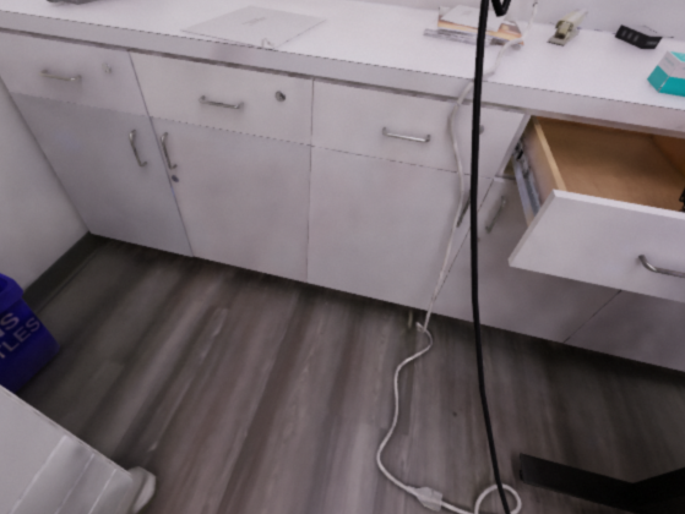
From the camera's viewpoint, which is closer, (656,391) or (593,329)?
(593,329)

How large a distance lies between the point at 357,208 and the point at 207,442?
2.593ft

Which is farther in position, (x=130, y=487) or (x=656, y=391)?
(x=656, y=391)

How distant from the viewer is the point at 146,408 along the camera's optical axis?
3.375 feet

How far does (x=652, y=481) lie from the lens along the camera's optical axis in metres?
0.896

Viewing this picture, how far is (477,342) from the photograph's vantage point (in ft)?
0.890

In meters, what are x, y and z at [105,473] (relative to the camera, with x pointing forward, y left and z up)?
(0.729, 0.506, -0.461)

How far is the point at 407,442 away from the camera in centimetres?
104.8

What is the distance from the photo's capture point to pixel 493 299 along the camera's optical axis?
1.134 meters

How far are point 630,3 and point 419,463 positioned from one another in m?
1.430

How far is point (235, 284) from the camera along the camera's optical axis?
4.503ft

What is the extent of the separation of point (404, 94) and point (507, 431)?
101.6cm

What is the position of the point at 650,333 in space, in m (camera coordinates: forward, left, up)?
(1.100, -0.917, -0.227)

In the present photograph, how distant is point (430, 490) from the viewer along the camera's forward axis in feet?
3.117

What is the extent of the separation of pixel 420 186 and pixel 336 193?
0.743 feet

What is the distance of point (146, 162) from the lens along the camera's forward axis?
1012 millimetres

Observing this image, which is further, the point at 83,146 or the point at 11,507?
the point at 83,146

